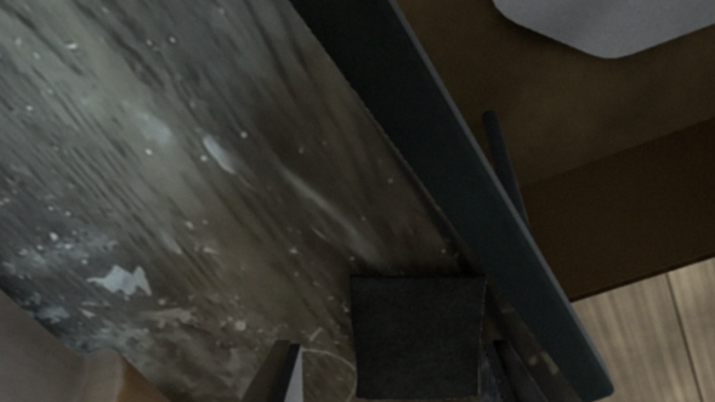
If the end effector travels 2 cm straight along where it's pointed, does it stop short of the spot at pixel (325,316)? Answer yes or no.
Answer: No
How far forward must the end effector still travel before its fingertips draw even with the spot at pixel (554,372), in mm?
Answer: 15 mm
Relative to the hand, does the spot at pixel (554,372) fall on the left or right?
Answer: Right
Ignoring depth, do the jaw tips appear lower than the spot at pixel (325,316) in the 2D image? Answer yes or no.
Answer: Yes
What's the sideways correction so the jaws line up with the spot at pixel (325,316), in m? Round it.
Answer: 0.02 m left
